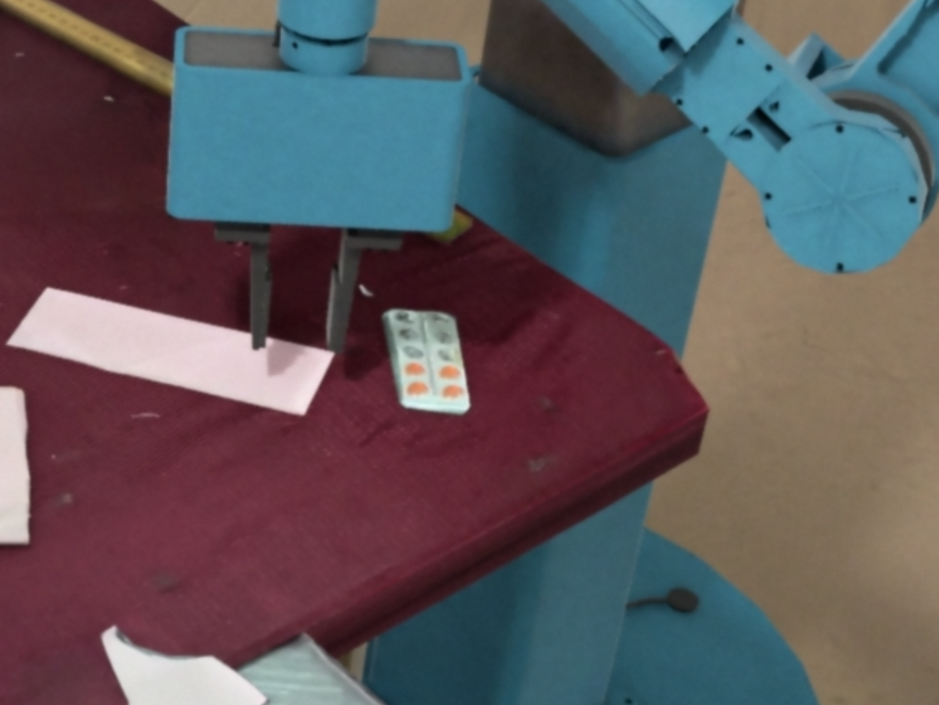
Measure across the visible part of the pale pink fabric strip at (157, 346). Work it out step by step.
Physical size ≈ 16.3 cm
Edge pixels: (26, 316), (319, 384)
Apparent size = √((319 - 26)² + (384 - 316)²) = 301 px
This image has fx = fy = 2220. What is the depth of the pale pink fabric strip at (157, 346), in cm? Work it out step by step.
Distance from the camera = focal length · physical size / apparent size = 2220 · 16.3 / 301 = 120.2 cm
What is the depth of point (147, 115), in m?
1.393
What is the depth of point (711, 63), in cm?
101.7
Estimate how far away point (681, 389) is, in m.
1.214
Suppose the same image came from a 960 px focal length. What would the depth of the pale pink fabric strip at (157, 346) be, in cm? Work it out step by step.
Distance from the camera = focal length · physical size / apparent size = 960 · 16.3 / 301 = 52.0 cm
